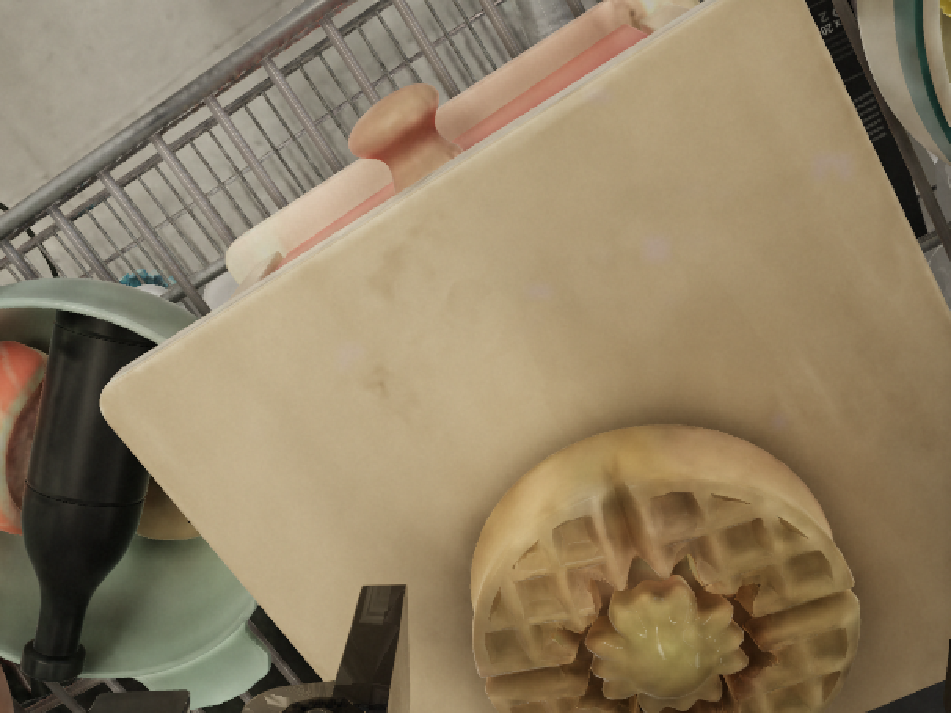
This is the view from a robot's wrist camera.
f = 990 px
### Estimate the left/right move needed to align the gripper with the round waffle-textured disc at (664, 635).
Right: 2 mm.

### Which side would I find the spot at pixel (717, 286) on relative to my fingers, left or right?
Right.

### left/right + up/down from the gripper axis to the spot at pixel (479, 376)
Left: 31 mm, then up: 34 mm.

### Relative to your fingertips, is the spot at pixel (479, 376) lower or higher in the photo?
Higher.

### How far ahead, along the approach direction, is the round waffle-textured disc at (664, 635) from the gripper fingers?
Roughly 6 mm.

